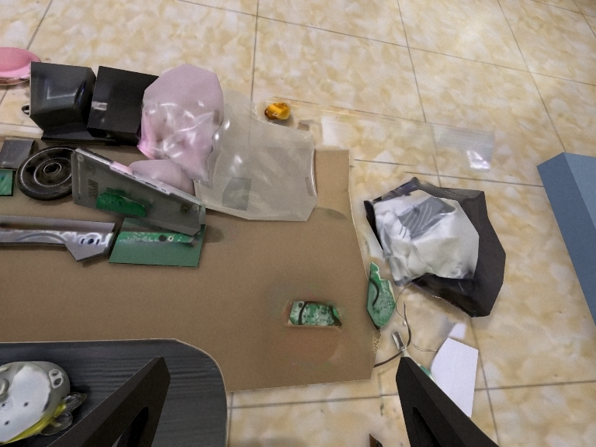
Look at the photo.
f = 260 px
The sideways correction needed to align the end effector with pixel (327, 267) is 2.6 inches to the right.
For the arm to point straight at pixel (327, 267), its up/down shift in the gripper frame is 8.8 inches down.
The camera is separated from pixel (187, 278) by 18.4 inches.
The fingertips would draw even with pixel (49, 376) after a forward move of 1.8 inches.
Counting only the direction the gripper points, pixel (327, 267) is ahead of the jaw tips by 14.3 inches.
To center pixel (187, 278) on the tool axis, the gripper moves 7.6 inches to the left and 8.0 inches down.
